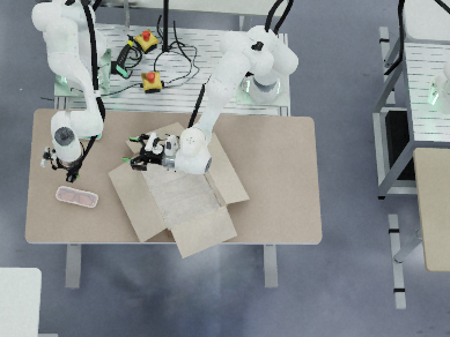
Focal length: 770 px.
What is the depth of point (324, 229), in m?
4.240
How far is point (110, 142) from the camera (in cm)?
325.3
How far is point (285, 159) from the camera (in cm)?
335.2
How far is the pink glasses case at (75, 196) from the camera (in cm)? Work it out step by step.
Real size ≈ 16.3 cm
Edge pixels: (56, 192), (96, 201)
Apparent size = √((96 - 56)² + (201 - 192)²) = 41 px
Distance = focal length · real size / apparent size = 770 · 16.3 / 41 = 306.1 cm
